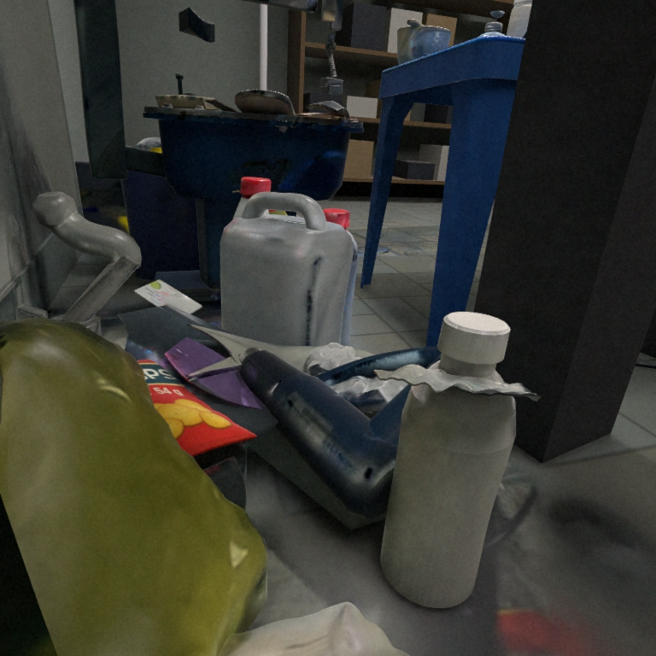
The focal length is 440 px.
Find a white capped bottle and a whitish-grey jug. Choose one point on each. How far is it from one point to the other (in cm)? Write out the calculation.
White capped bottle: pixel (431, 471), depth: about 30.7 cm
Whitish-grey jug: pixel (264, 266), depth: about 60.1 cm
Difference in the image plane: about 24.4 cm
Depth difference = 60.1 - 30.7 = 29.4 cm
Straight-line distance = sqrt(difference in the image plane^2 + depth difference^2) = sqrt(24.4^2 + 29.4^2) = 38.2 cm
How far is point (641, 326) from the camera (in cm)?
51.2
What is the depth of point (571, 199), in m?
0.440
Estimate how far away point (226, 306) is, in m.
0.681
